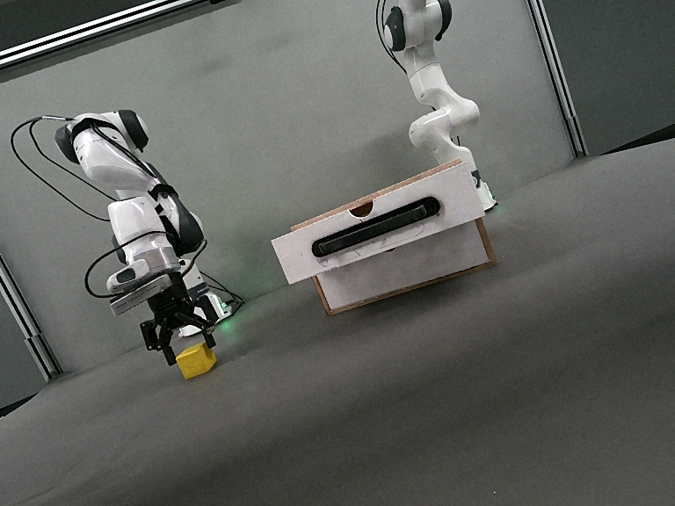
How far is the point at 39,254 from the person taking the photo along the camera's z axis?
1201 millimetres

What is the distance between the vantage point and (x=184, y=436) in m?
0.41

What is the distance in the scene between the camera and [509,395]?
26.1cm

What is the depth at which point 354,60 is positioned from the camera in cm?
128.7

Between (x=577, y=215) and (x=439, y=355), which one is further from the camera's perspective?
(x=577, y=215)

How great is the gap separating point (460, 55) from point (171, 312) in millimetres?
1460

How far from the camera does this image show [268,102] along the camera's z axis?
4.139 ft

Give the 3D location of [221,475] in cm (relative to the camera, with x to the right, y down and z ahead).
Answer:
(-11.2, 21.6, 30.6)

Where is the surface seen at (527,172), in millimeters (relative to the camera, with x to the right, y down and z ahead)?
(842, -356, 1394)

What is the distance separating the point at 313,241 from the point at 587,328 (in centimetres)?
36.0

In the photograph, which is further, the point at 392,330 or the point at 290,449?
the point at 392,330

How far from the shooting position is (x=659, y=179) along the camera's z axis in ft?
2.23

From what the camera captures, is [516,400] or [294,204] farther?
[294,204]

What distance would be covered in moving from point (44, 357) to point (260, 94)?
130.5 cm

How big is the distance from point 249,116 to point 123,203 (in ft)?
2.56

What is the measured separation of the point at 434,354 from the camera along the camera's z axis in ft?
1.20

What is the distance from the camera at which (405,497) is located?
21.1 cm
